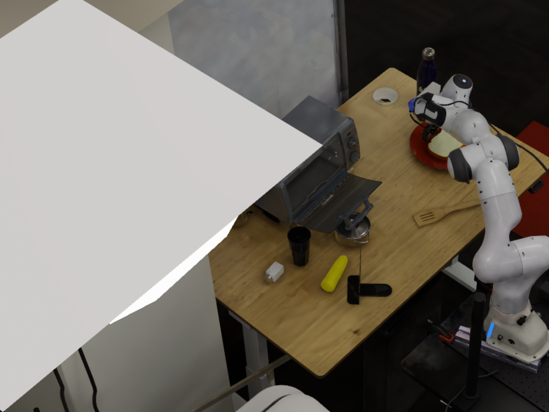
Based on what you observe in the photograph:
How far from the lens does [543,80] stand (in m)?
5.879

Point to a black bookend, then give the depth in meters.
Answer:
(376, 289), 4.074 meters

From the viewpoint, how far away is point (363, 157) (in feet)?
14.649

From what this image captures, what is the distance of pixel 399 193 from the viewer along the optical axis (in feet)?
14.256

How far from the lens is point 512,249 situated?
145.57 inches

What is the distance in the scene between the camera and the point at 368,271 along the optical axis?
4127 mm

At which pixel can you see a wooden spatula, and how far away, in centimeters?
(436,216), 425.8 centimeters

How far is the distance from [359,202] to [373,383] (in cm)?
69.9

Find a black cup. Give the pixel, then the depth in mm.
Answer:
(296,245), 4055 mm

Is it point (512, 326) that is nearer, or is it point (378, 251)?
point (512, 326)

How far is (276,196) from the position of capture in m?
4.116

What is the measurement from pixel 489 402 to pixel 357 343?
1.444 ft

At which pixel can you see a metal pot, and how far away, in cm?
[349, 242], 416.5 cm

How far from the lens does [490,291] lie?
4143 mm

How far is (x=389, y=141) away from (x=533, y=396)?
1108 mm

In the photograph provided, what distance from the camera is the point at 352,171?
14.268ft

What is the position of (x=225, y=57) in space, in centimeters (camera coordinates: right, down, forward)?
(-16.0, -48.1, 408.4)

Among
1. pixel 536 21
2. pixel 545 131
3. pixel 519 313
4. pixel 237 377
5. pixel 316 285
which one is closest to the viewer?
pixel 519 313

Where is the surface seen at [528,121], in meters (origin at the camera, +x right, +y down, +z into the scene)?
(1.147, -0.380, 5.704)

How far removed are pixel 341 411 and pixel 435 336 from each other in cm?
82.4

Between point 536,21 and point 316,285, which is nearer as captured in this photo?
point 316,285
